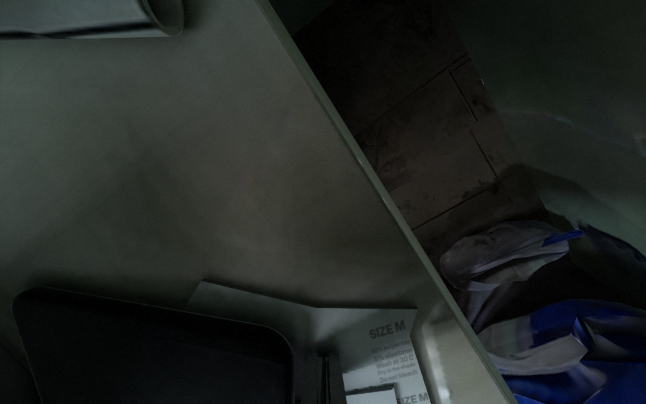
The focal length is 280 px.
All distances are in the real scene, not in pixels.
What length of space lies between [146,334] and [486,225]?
3.142ft

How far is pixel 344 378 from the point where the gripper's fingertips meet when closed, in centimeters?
1.3

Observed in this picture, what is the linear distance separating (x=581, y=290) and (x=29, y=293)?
89.5cm

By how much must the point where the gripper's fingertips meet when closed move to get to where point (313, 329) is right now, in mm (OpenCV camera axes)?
(-4, -18, 0)

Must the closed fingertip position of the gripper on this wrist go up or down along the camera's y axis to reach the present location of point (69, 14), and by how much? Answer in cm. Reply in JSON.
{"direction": "up", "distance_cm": 13.4}

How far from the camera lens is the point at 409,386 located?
0.412 ft

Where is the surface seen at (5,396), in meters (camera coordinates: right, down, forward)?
(-0.176, 0.108, 0.152)

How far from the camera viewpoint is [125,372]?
134 millimetres

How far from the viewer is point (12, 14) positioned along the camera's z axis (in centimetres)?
8.9

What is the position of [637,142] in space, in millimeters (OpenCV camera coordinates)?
(471, -89, 412)

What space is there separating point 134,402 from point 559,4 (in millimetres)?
653

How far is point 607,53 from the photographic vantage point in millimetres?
380

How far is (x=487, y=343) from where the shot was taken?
0.541 metres

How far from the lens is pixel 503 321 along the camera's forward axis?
0.549 metres

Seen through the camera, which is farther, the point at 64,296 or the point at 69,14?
the point at 64,296

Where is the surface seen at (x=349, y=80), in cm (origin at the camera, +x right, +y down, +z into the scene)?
(7.8, -36.0, 81.6)

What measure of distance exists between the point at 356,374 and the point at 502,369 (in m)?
0.561

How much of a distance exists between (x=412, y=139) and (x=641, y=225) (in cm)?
51.0

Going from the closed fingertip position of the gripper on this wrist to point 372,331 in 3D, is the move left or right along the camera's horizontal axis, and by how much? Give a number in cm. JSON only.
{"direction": "right", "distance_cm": 2.1}

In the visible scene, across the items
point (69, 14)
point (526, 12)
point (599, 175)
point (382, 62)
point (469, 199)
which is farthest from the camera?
point (469, 199)

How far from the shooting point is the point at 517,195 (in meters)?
0.833

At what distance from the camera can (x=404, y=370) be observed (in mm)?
124

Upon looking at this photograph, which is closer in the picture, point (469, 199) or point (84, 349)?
point (84, 349)

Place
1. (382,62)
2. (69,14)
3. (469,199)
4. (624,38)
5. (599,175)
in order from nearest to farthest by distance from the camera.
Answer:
(69,14), (624,38), (599,175), (382,62), (469,199)

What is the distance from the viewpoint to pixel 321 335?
0.125m

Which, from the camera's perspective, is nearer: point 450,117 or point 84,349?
point 84,349

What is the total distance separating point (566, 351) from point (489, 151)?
531 mm
